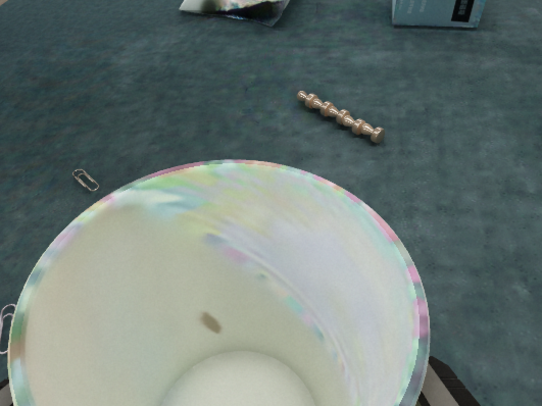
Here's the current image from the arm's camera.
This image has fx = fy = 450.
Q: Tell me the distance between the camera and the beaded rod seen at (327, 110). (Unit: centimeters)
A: about 34.5 cm
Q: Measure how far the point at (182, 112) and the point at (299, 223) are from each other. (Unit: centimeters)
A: about 27.1 cm
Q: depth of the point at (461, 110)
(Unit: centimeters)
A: about 34.8 cm
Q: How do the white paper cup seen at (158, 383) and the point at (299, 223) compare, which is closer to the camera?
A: the point at (299, 223)
